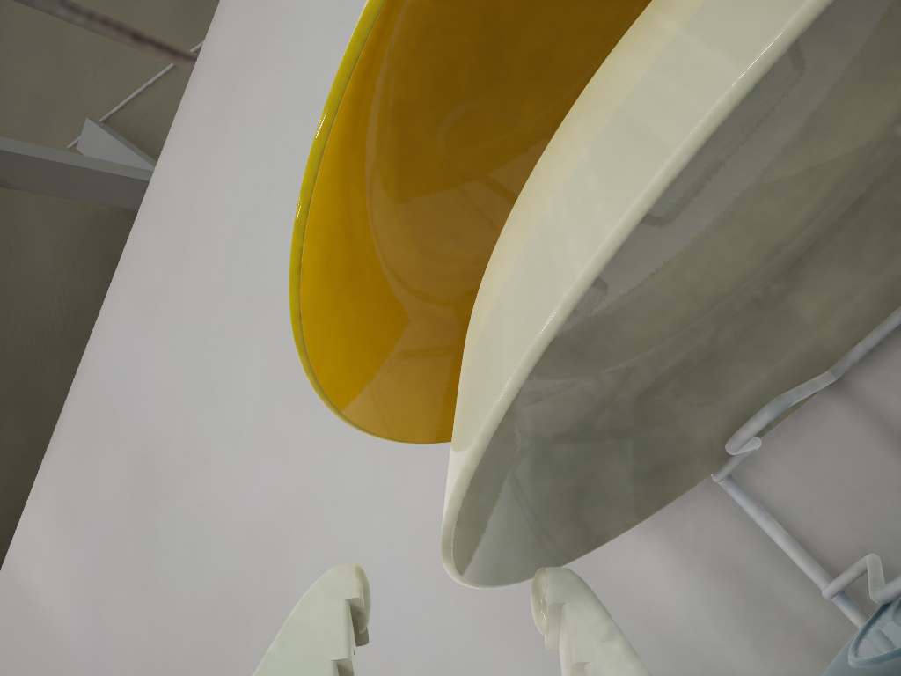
1. does the wire plate rack at 746,433 fall within 5 cm of gripper tips
(yes/no)
no
2. What is the remaining forward travel for the fingers to reach point 648,0, in centimetres?
10.5 cm in the pointing direction.
3. Where along the depth axis is point 399,448, counting from the camera, in centimetres?
I'd estimate 34.6 cm.
4. How much farther forward along the gripper's axis is point 869,217 than the fingertips, in centimetres?
Close to 12.0 cm.
